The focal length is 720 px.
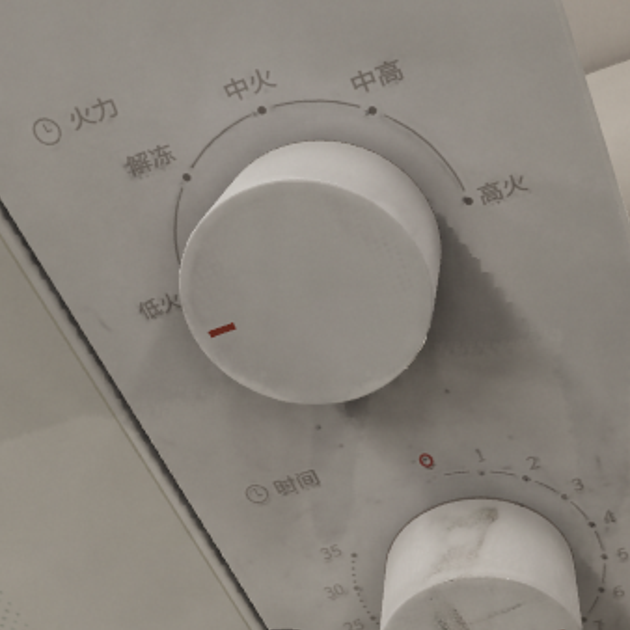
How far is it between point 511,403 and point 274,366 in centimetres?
4.5

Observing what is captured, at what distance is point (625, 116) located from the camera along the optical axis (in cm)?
66.9

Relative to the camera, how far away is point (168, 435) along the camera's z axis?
0.146 metres

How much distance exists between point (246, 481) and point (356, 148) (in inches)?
2.76

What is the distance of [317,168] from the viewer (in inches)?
3.98

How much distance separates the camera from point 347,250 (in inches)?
4.00

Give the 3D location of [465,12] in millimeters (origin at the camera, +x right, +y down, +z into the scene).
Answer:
(21, -44, 98)

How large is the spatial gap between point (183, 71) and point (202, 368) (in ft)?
0.172

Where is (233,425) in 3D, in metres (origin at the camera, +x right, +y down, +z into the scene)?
(-0.013, 0.019, 0.143)

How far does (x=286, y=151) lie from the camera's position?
0.361 ft

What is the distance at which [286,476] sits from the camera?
5.77 inches

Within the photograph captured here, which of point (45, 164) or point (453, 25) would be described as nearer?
point (453, 25)

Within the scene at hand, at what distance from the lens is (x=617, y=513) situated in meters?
0.138

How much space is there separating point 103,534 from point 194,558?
18 mm

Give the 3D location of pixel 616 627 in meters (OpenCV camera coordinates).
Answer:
(0.062, 0.063, 0.152)

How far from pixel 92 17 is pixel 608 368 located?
0.100 m

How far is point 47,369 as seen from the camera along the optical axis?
0.471 feet

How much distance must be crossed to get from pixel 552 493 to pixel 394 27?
0.091 meters

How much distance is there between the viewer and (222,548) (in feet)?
0.519
